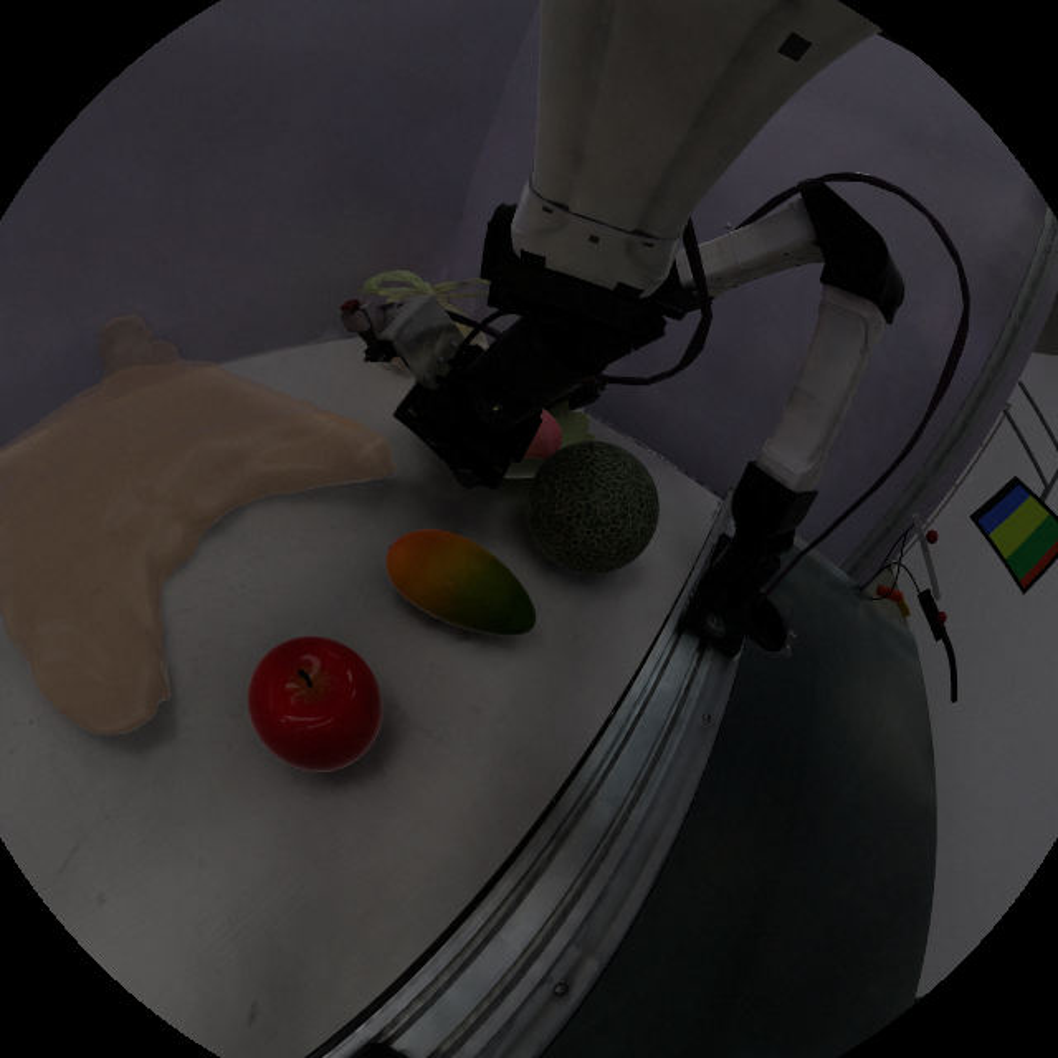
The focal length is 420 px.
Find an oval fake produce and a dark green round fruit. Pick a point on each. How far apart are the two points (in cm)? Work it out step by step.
Oval fake produce: at (440, 579), depth ≈ 28.2 cm
Dark green round fruit: at (597, 506), depth ≈ 33.5 cm
Difference in the image plane ≈ 12.7 cm
Depth difference = 33.5 - 28.2 = 5.3 cm
Distance = √(difference in the image plane² + depth difference²) = √(12.7² + 5.3²) = 13.8 cm
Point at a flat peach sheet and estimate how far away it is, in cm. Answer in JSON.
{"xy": [106, 476], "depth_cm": 23.3}
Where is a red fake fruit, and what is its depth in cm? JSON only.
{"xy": [316, 721], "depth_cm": 17.1}
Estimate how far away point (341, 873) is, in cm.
16.3
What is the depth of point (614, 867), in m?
0.209
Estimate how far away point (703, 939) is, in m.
0.169
